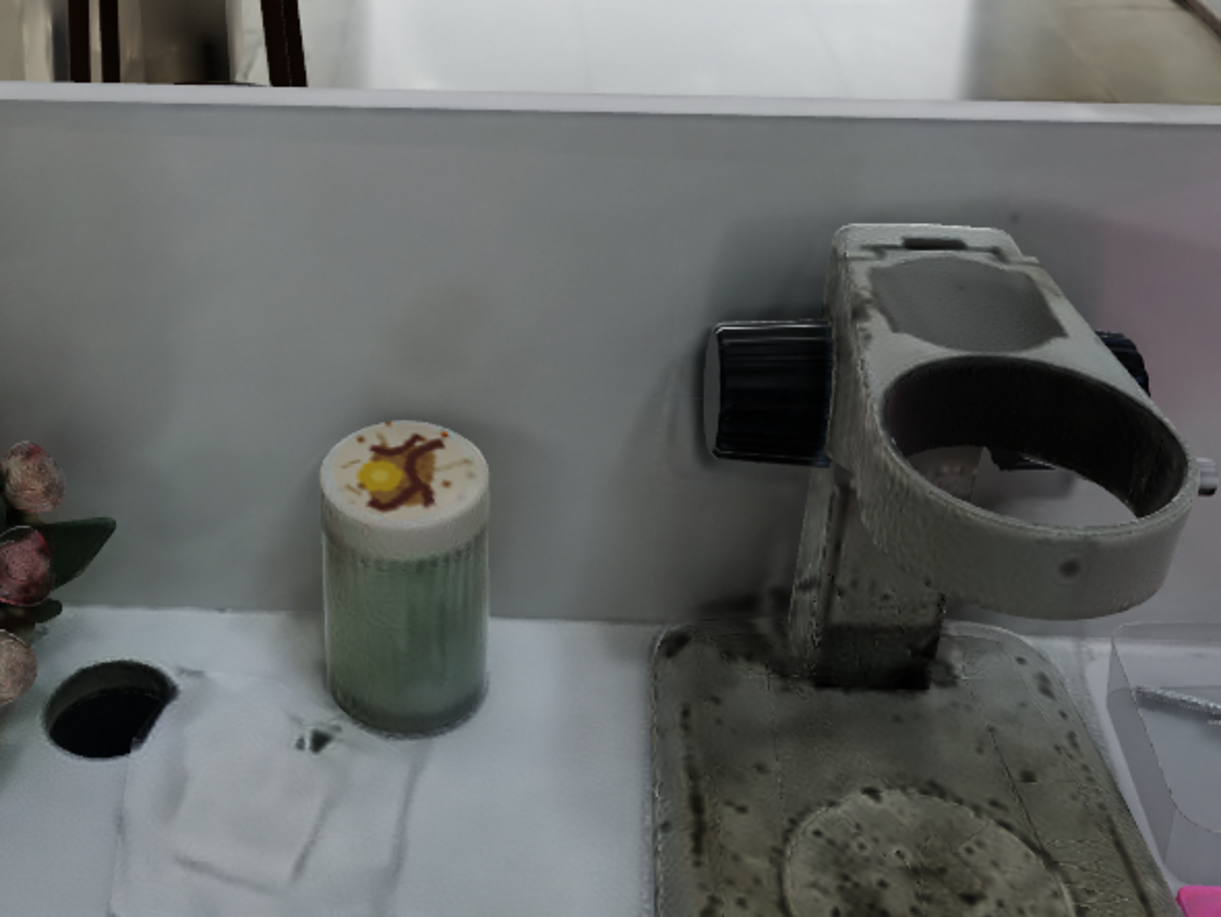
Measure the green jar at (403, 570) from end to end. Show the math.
Actual size ≈ 12.4 cm
Edges: (403, 420), (403, 734)
Size in the image = 734 − 420 = 314 px
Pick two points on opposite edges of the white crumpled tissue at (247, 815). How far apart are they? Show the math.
Actual size ≈ 10.5 cm
Edges: (124, 799), (399, 835)
Size in the image = √((399 − 124)² + (835 − 799)²) = 277 px
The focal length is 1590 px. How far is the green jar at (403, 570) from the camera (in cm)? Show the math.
Depth = focal length × actual size ÷ size in the image = 1590 × 12.4 ÷ 314 = 62.8 cm
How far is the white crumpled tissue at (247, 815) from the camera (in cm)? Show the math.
Depth = focal length × actual size ÷ size in the image = 1590 × 10.5 ÷ 277 = 60.3 cm
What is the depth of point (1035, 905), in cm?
54.4
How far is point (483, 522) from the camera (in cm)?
60.5
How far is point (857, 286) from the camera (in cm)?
52.5
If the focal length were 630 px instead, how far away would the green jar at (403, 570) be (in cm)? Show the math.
Depth = focal length × actual size ÷ size in the image = 630 × 12.4 ÷ 314 = 24.9 cm
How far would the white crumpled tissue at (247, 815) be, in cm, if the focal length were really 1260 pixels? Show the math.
Depth = focal length × actual size ÷ size in the image = 1260 × 10.5 ÷ 277 = 47.8 cm
